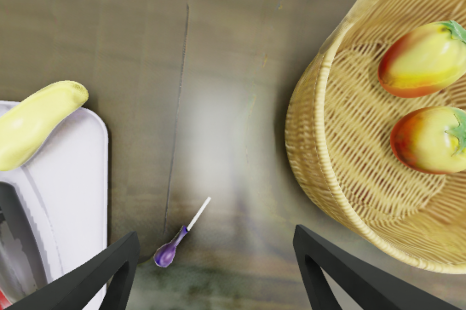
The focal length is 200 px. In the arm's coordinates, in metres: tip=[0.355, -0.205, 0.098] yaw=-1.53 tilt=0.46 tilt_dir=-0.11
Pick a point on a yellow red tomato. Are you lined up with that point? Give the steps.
Yellow red tomato: at (457, 137)
Where the gripper would land: (207, 200)
Gap right in the picture: about 0.226 m
Gap up in the picture: about 0.060 m
Picture right, in the arm's axes = (cos(yaw), sin(yaw)) = (cos(-1.53), sin(-1.53)) = (0.041, -0.999)
Picture up, in the arm's axes = (-sin(yaw), cos(yaw)) = (0.999, 0.041)
Move = gap right * picture right + gap up * picture up = 0.226 * (0.041, -0.999) + 0.060 * (0.999, 0.041) = (0.069, -0.223) m
Goal = tip + move = (0.355, -0.205) + (0.069, -0.223) = (0.424, -0.428) m
Length of the move = sqrt(0.069^2 + (-0.223)^2) = 0.233 m
Lined up (within 0.02 m)? 0.233 >= 0.02, so no
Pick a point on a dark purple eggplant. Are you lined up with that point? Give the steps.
Dark purple eggplant: at (11, 258)
Where the gripper would land: (207, 200)
Gap right in the picture: about -0.182 m
Gap up in the picture: about -0.043 m
Picture right, in the arm's axes = (cos(yaw), sin(yaw)) = (cos(-1.53), sin(-1.53)) = (0.041, -0.999)
Picture up, in the arm's axes = (-sin(yaw), cos(yaw)) = (0.999, 0.041)
Move = gap right * picture right + gap up * picture up = -0.182 * (0.041, -0.999) + (-0.043) * (0.999, 0.041) = (-0.050, 0.180) m
Goal = tip + move = (0.355, -0.205) + (-0.050, 0.180) = (0.305, -0.025) m
Length of the move = sqrt((-0.050)^2 + 0.180^2) = 0.187 m
Lined up (within 0.02 m)? 0.187 >= 0.02, so no
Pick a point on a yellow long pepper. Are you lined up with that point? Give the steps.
Yellow long pepper: at (21, 143)
Where the gripper would land: (207, 200)
Gap right in the picture: about -0.172 m
Gap up in the picture: about 0.063 m
Picture right, in the arm's axes = (cos(yaw), sin(yaw)) = (cos(-1.53), sin(-1.53)) = (0.041, -0.999)
Picture up, in the arm's axes = (-sin(yaw), cos(yaw)) = (0.999, 0.041)
Move = gap right * picture right + gap up * picture up = -0.172 * (0.041, -0.999) + 0.063 * (0.999, 0.041) = (0.056, 0.174) m
Goal = tip + move = (0.355, -0.205) + (0.056, 0.174) = (0.411, -0.031) m
Length of the move = sqrt(0.056^2 + 0.174^2) = 0.183 m
Lined up (within 0.02 m)? 0.183 >= 0.02, so no
